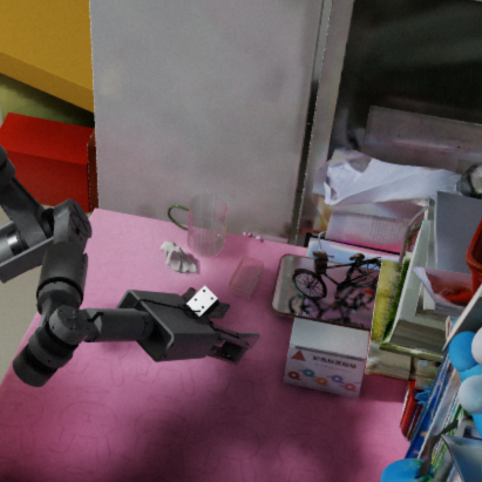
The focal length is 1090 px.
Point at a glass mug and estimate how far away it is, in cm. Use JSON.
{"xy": [203, 209], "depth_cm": 174.0}
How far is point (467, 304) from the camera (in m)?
1.40
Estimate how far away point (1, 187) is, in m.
1.44
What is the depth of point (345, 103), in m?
1.67
